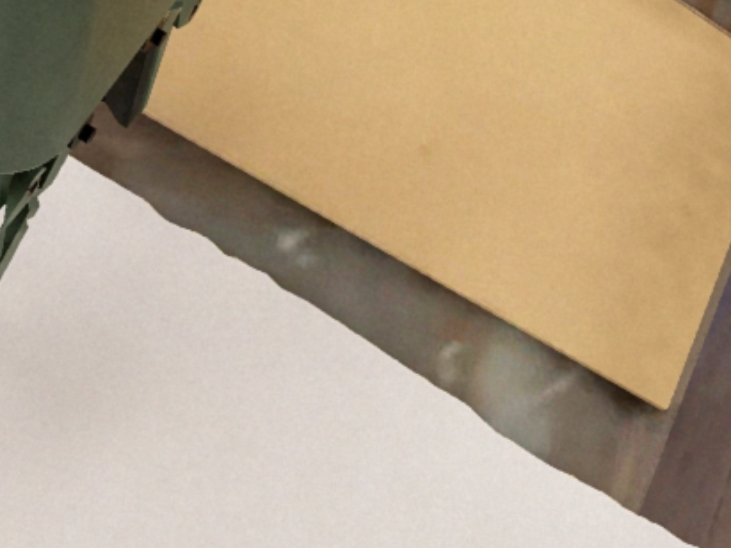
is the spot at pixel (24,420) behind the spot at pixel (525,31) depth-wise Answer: No
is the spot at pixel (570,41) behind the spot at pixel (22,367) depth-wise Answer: Yes
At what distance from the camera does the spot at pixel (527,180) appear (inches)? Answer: 18.3 in
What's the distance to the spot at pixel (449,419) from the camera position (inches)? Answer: 16.7 in
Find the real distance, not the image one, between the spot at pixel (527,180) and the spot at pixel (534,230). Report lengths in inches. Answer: 0.8 in
